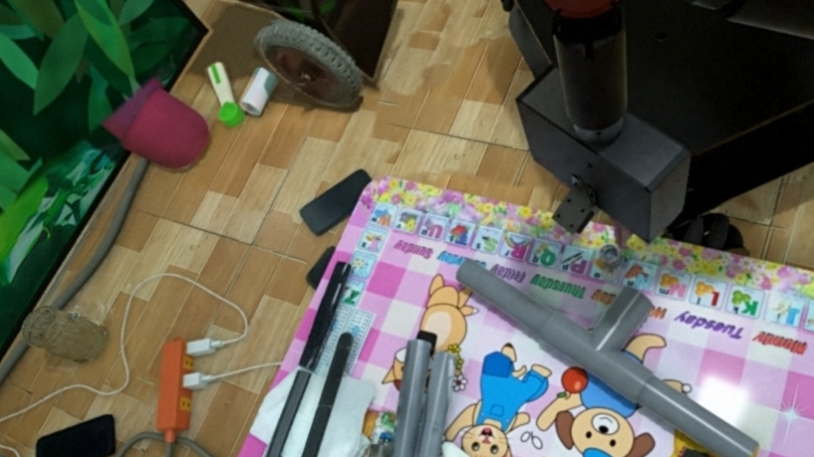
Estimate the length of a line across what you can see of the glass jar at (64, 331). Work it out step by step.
Actual span ~ 9.3 cm
Edge pixels: (56, 357), (71, 311)
Span in the image = sqrt((71 - 56)**2 + (357 - 311)**2) = 48 px
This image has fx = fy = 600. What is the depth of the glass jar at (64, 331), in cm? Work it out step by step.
Depth = focal length * actual span / span in the image = 600 * 9.3 / 48 = 116.2 cm
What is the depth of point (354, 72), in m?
1.187
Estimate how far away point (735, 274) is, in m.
0.649
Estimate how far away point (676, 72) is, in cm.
77.4
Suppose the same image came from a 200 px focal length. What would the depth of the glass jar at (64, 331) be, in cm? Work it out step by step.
Depth = focal length * actual span / span in the image = 200 * 9.3 / 48 = 38.8 cm
